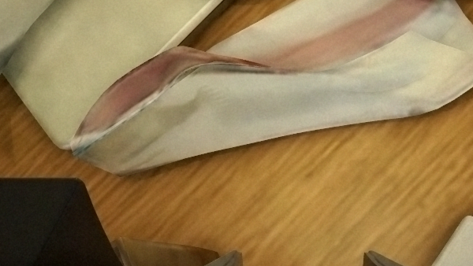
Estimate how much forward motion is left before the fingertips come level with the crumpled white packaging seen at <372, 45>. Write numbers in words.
One hundred seventy-nine millimetres.
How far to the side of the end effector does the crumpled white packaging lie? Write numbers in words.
Forty-two millimetres right.
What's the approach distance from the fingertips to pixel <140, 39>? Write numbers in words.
One hundred ninety-nine millimetres.
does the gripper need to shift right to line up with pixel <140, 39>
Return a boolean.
False
